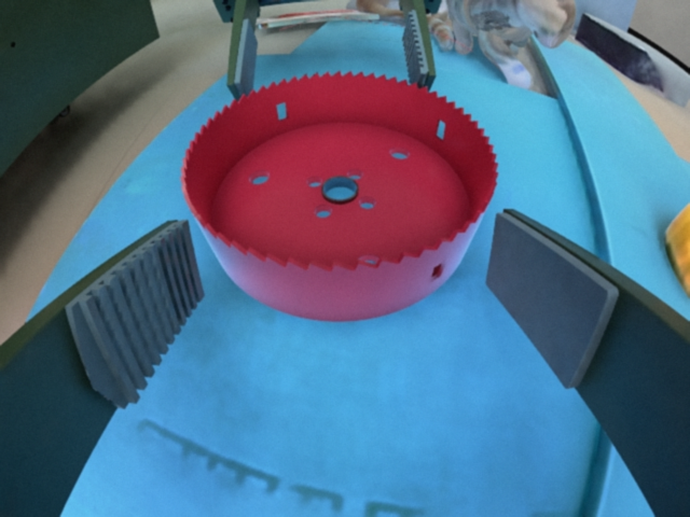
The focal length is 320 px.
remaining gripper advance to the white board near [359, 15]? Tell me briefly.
About 378 mm, forward only.
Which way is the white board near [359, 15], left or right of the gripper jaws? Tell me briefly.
Right, as far as I can tell.
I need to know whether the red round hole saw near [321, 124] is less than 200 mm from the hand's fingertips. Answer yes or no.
yes
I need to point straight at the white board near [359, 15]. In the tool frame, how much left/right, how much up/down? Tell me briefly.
The gripper should go 30 mm right and 203 mm up.
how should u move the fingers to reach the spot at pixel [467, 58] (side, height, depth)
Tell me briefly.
It's 138 mm right, 119 mm up and 256 mm forward.
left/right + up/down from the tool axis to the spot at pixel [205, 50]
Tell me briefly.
Translate 184 mm left and 160 mm up.
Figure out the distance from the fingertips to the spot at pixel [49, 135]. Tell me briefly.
My estimate: 443 mm.
